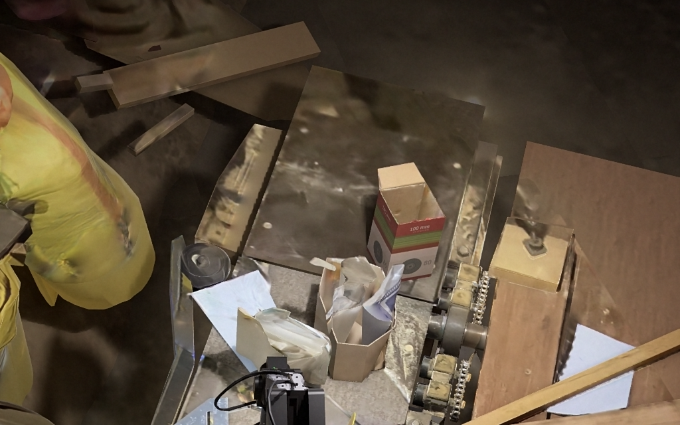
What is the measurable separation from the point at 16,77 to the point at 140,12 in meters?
0.60

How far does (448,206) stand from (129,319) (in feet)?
3.75

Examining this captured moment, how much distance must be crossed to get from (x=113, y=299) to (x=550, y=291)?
109.9 cm

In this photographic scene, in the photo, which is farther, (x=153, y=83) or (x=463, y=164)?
(x=153, y=83)

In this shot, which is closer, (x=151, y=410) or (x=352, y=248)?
(x=352, y=248)

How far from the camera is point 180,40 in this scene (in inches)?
176.82

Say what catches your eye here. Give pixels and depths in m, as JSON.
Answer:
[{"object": "light wooden plank", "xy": [620, 366], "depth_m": 3.214}, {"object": "chain drive machine", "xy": [445, 332], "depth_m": 3.287}, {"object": "brown board", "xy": [125, 91], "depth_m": 4.238}, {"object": "cardboard box", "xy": [403, 222], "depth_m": 3.379}]

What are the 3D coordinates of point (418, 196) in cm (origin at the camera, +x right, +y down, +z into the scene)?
(16.4, -3.3, 333.5)

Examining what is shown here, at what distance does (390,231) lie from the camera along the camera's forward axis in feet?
10.68

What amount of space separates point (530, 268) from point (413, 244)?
272 millimetres

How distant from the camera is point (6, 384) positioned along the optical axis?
144.46 inches

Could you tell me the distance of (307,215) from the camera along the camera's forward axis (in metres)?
3.45

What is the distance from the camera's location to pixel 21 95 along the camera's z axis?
3.73 m

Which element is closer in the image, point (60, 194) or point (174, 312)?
point (174, 312)

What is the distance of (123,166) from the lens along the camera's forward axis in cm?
454.1

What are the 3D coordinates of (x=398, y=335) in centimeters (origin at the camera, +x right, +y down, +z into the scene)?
(11.8, 24.9, 324.6)

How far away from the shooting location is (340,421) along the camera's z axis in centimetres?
307.6

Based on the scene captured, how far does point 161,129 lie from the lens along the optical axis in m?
4.05
